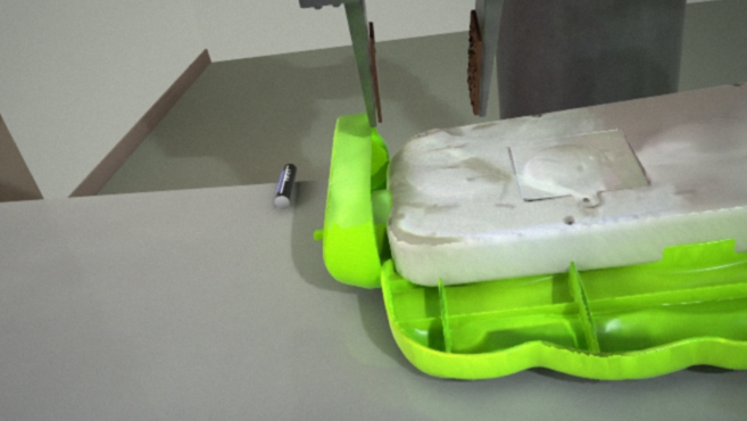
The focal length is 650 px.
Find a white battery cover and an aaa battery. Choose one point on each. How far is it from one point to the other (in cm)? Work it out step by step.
White battery cover: at (534, 165), depth ≈ 31.6 cm
Aaa battery: at (284, 197), depth ≈ 42.5 cm
Difference in the image plane ≈ 12.7 cm
Depth difference = 42.5 - 31.6 = 10.9 cm
Distance = √(difference in the image plane² + depth difference²) = √(12.7² + 10.9²) = 16.7 cm
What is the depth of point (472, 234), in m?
0.291
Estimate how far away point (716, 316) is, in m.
0.265
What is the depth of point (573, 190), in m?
0.299
